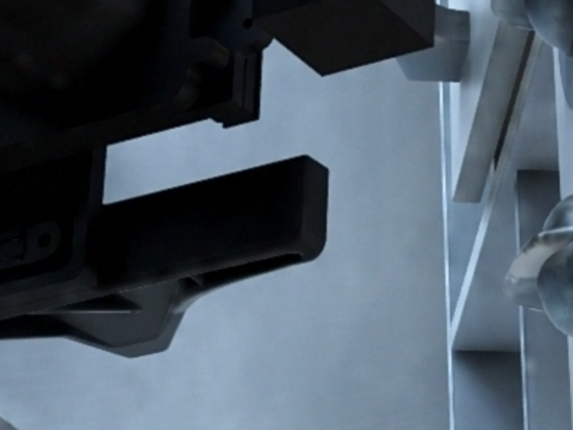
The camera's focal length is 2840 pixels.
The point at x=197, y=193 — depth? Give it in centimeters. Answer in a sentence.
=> It's about 59.7 centimeters away.
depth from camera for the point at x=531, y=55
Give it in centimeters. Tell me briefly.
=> About 79.2 centimeters from the camera.
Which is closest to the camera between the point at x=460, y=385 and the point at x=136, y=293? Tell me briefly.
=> the point at x=136, y=293
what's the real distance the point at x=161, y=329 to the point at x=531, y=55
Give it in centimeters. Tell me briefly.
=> ~17.2 centimeters
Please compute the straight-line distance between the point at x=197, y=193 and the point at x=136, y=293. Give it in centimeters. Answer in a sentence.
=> I'd say 5.9 centimeters.
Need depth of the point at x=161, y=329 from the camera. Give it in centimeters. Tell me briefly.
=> Close to 67.0 centimeters.
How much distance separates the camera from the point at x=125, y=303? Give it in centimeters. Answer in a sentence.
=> I'd estimate 65.3 centimeters.
